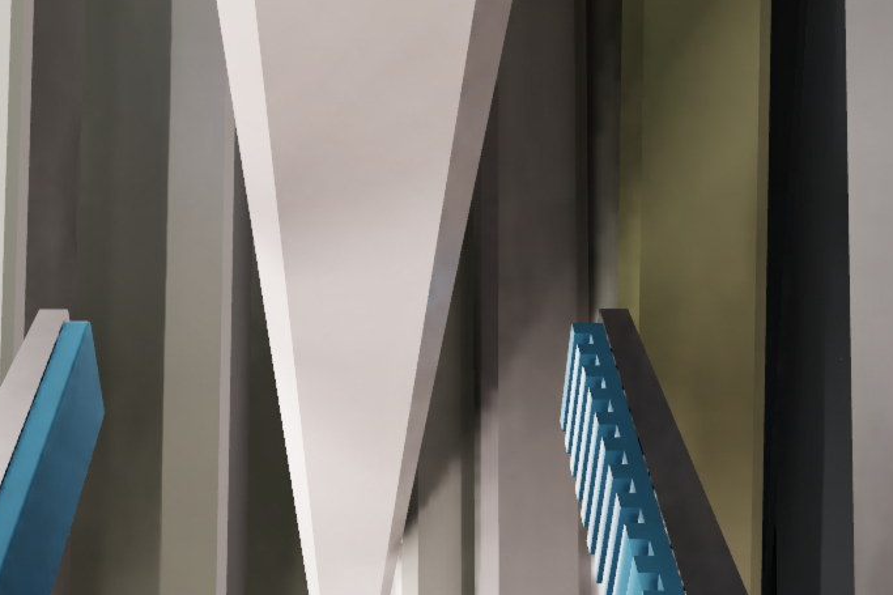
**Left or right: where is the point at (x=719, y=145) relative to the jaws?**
right

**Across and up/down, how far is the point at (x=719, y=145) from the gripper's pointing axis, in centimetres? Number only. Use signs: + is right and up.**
[8, -3]

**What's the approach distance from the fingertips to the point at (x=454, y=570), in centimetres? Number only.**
9

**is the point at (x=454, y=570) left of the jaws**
No

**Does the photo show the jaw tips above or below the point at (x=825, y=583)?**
Above

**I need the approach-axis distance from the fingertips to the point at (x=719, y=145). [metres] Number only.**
0.11

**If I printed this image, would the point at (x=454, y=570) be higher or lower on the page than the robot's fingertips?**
Lower

